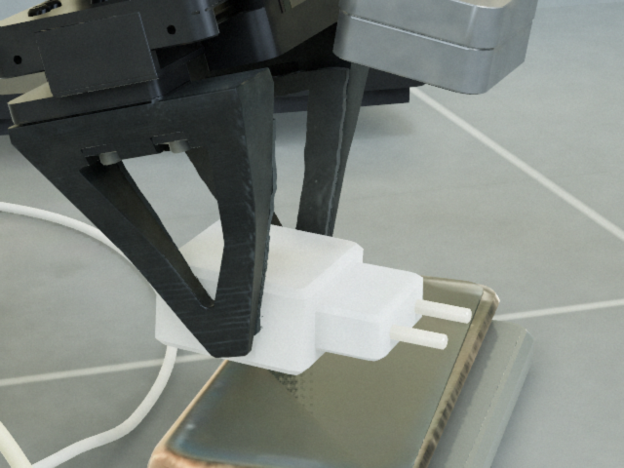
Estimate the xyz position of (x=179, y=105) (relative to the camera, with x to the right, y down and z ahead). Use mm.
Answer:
(-33, -32, 537)

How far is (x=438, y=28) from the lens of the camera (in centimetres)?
52.3

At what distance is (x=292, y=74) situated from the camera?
605 mm

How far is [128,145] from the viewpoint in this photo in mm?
550

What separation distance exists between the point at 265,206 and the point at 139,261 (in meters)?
0.040

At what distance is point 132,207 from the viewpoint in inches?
22.50

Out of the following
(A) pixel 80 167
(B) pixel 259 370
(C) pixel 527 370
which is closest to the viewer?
(A) pixel 80 167

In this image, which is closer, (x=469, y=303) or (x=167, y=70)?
(x=167, y=70)

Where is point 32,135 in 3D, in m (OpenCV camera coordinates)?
(-0.072, -0.025, 0.557)

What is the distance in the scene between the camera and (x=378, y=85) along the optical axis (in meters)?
0.916

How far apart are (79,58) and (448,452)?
0.162 metres

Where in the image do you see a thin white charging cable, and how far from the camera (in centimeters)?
[101,440], 63.2 centimeters

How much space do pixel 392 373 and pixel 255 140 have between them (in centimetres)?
12.5

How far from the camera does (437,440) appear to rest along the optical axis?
608 millimetres

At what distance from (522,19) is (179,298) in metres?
0.118

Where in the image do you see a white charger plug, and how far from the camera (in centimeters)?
(352,314), 57.5 centimeters

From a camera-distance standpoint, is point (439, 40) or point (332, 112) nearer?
point (439, 40)

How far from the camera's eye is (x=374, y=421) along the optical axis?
61.3 cm

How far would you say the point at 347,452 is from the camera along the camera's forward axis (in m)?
0.595
